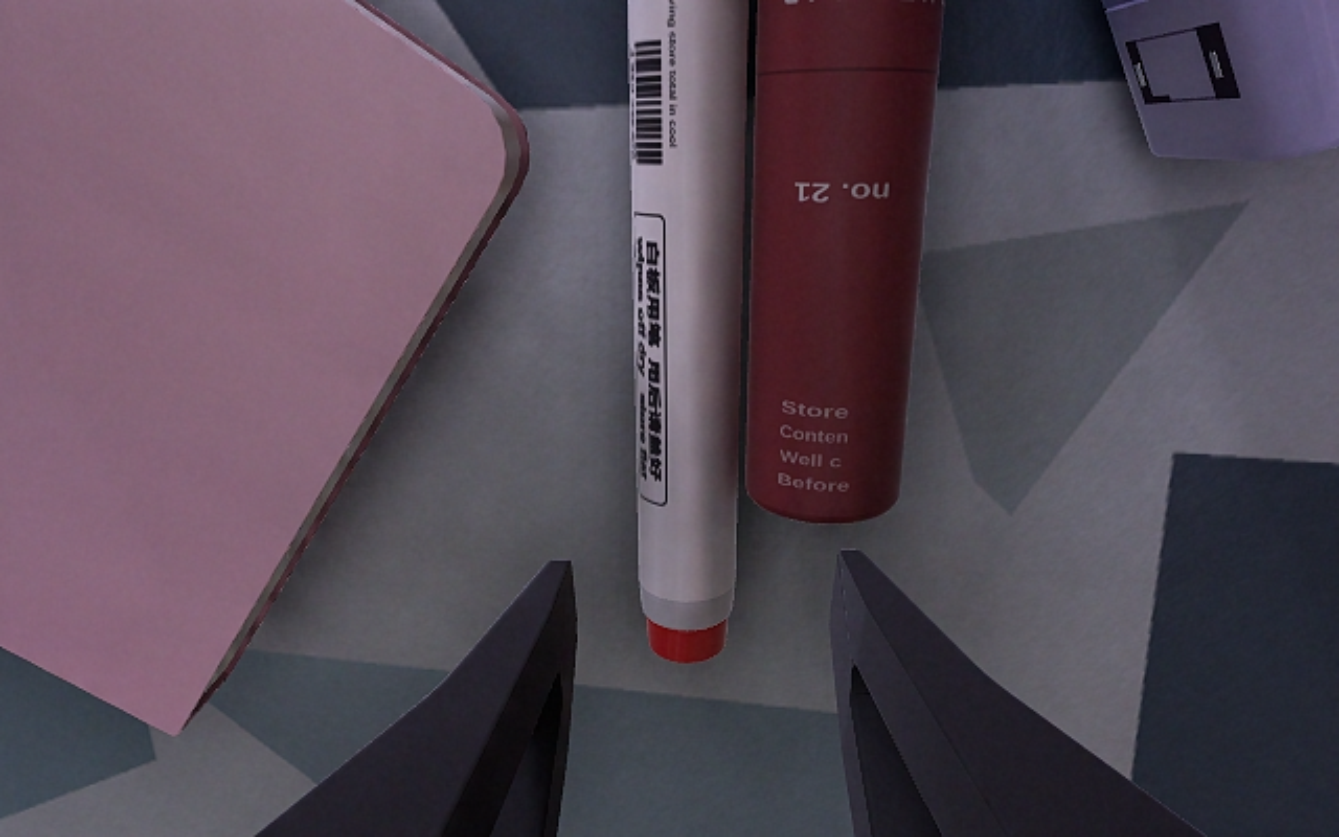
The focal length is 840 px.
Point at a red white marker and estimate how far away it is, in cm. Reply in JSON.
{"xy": [689, 396], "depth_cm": 11.5}
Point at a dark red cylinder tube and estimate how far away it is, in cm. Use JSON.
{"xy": [842, 350], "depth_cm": 10.6}
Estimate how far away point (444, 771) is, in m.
0.067
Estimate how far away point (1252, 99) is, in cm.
8.7
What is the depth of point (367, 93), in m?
0.093
